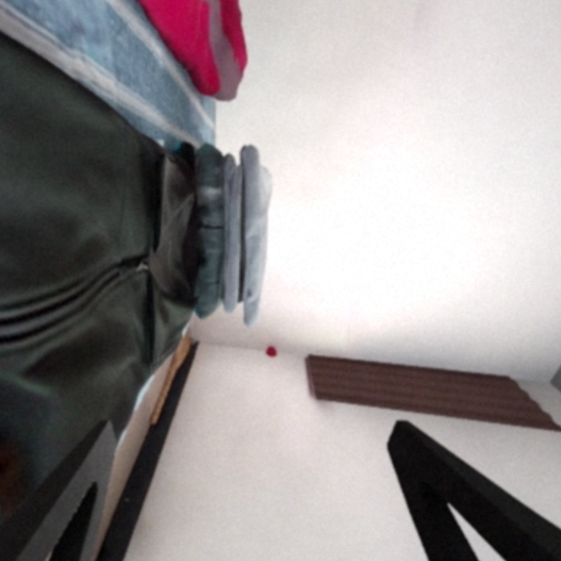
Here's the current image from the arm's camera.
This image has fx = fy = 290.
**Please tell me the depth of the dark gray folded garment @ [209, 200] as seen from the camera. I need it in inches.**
Around 16.0 inches.

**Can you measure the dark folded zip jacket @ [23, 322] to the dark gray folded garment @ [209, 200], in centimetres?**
Roughly 33.0 centimetres.

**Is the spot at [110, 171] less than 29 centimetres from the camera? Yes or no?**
Yes

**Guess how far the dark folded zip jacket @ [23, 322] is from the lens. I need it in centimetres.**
Maybe 10.6 centimetres.

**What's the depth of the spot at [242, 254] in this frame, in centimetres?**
Its depth is about 43.4 centimetres.

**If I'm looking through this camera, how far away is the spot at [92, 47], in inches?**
Close to 7.5 inches.

